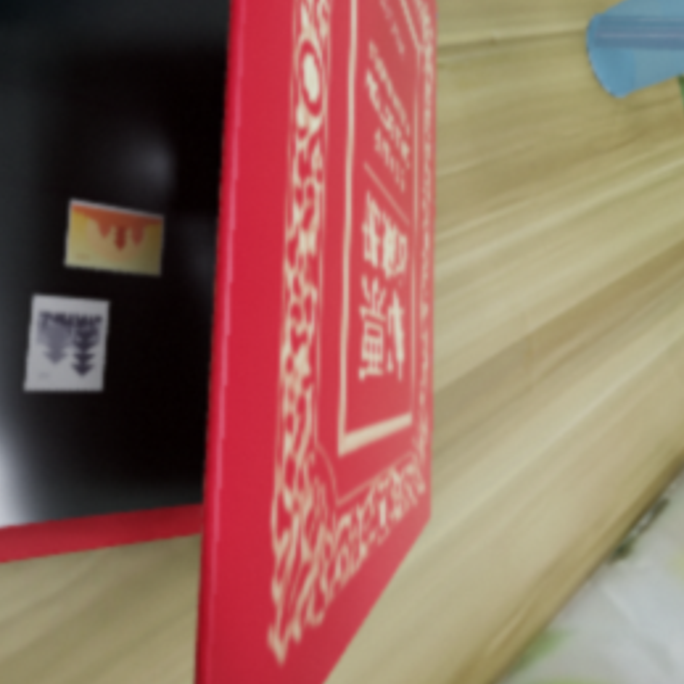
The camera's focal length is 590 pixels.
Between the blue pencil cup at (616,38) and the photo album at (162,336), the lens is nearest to the photo album.
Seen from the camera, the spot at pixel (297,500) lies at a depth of 14.3 cm.
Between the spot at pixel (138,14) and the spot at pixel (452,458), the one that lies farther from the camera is the spot at pixel (452,458).
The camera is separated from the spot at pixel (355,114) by 18.7 cm.
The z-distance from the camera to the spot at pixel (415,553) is 39.5 cm.
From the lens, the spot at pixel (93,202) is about 27.5 cm away.
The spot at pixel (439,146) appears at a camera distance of 41.8 cm.
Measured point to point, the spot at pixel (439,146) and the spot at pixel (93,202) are 24.8 cm apart.
